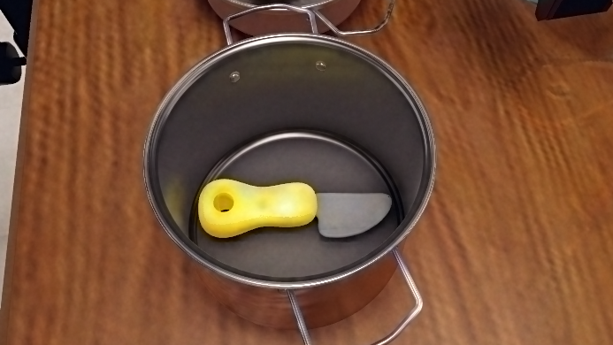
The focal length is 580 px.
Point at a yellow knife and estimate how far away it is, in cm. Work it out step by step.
Pixel: (290, 208)
Edge pixels: (198, 208), (390, 208)
Apparent size = 390 - 198 = 192 px
Real size: about 7.8 cm
Distance from the camera = focal length * real size / apparent size = 580 * 7.8 / 192 = 23.6 cm
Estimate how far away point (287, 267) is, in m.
0.238
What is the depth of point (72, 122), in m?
0.272
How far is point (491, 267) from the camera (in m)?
0.243
